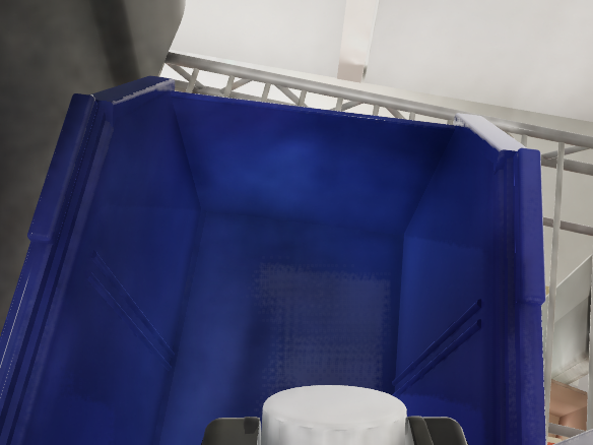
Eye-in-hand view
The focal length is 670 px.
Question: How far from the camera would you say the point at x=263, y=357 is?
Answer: 29.1 centimeters

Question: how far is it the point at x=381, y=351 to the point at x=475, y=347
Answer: 11.0 centimeters

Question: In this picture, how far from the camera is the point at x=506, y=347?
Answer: 17.0 centimeters

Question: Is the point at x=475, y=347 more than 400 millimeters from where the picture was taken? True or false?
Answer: False

